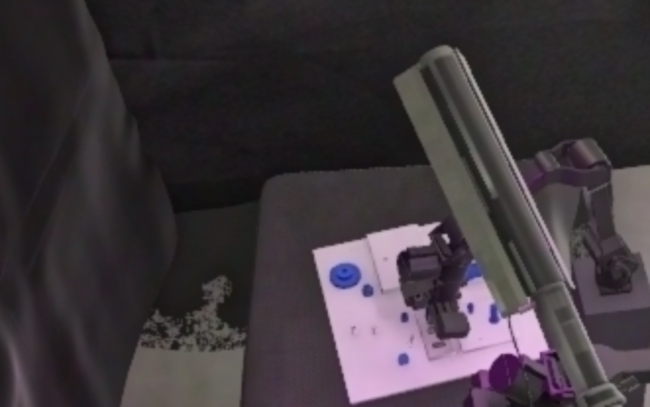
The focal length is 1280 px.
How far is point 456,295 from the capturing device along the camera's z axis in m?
2.329

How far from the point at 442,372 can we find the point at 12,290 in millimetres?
863

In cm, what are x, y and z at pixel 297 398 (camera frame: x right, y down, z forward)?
(-4.8, 35.7, 239.0)

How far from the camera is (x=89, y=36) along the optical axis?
2.979 m

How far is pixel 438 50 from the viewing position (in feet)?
5.548

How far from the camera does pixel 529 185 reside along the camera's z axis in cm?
217.3

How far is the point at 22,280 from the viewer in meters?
2.648

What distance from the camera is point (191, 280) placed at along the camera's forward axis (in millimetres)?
3572

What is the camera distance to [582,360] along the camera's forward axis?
5.015ft

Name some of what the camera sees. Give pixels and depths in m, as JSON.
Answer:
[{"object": "light stand", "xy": [491, 201], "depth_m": 1.618}]

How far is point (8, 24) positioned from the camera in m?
2.616

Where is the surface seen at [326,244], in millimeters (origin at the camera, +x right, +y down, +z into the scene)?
(6, 84, 2637)
